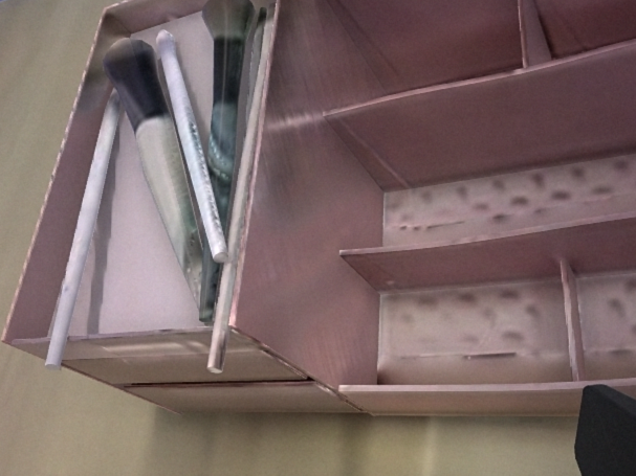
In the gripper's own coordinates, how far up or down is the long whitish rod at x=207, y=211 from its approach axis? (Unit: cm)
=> Down: 2.2 cm.
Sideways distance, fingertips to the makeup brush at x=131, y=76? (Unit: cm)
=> Left: 4.8 cm.
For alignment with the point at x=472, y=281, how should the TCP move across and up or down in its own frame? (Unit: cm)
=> Right: 9.1 cm, then down: 7.3 cm.
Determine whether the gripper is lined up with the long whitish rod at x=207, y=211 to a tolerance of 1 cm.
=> No.
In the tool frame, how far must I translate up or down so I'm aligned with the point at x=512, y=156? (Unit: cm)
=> Down: 2.9 cm.
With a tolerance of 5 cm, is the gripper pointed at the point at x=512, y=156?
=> No.
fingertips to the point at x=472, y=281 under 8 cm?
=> No.
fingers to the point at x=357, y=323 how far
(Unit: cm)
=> 18.3 cm.
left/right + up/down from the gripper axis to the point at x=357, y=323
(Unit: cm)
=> Right: 4.4 cm, then down: 8.8 cm.
